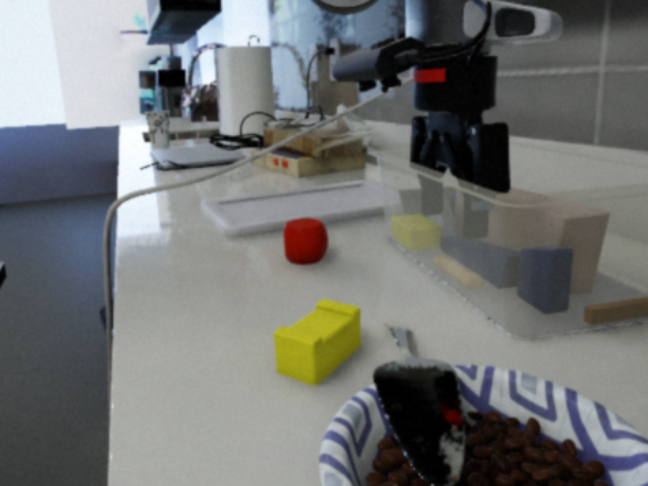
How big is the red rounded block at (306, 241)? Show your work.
Actual size ≈ 5.5 cm
Edge pixels: (306, 218), (306, 264)
Apparent size = 264 - 218 = 46 px
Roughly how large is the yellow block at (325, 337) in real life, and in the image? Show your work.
Actual size ≈ 7.4 cm
Edge pixels: (277, 370), (360, 315)
Apparent size = sqrt((360 - 277)^2 + (370 - 315)^2) = 100 px
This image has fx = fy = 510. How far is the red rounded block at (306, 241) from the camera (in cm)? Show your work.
Depth = focal length * actual size / apparent size = 510 * 5.5 / 46 = 61.0 cm
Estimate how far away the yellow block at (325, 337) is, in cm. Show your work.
Depth = focal length * actual size / apparent size = 510 * 7.4 / 100 = 37.7 cm
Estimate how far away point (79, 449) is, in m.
1.649
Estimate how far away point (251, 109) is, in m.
1.677
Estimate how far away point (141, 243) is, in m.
0.694
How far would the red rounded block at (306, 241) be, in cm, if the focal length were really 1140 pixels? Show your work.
Depth = focal length * actual size / apparent size = 1140 * 5.5 / 46 = 136.3 cm
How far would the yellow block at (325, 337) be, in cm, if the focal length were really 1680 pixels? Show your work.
Depth = focal length * actual size / apparent size = 1680 * 7.4 / 100 = 124.3 cm
